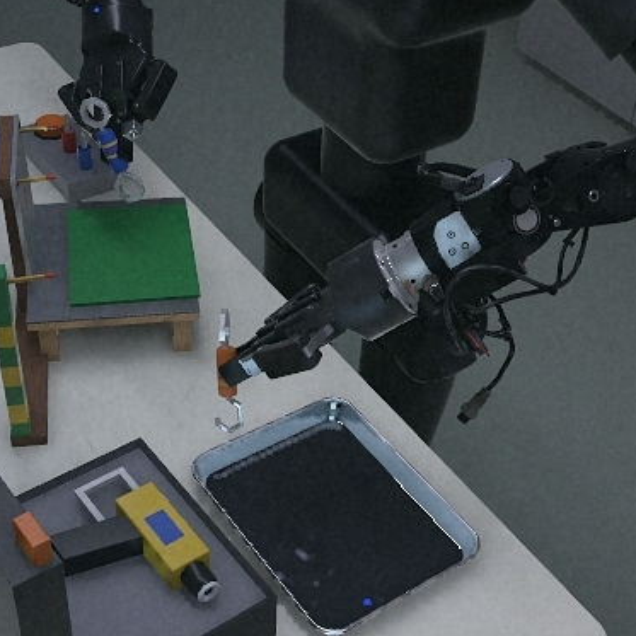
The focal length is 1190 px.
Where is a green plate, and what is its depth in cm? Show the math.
Location: (123, 273)
Opposite edges: (68, 259), (193, 251)
Size in pixels = √((193 - 68)² + (259 - 251)²) = 125 px
Real size ≈ 13.0 cm
Depth = focal length × real size / size in pixels = 1190 × 13.0 / 125 = 123.8 cm
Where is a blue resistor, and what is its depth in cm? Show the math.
Location: (118, 164)
Opposite edges: (88, 99), (136, 200)
Size in pixels = √((136 - 88)² + (200 - 99)²) = 112 px
Real size ≈ 11.4 cm
Depth = focal length × real size / size in pixels = 1190 × 11.4 / 112 = 121.1 cm
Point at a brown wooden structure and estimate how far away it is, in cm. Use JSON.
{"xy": [31, 360], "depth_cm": 120.6}
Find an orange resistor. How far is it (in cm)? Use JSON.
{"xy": [227, 352], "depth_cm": 101.9}
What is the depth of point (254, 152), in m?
2.85
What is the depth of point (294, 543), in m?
1.07
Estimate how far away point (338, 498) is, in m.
1.11
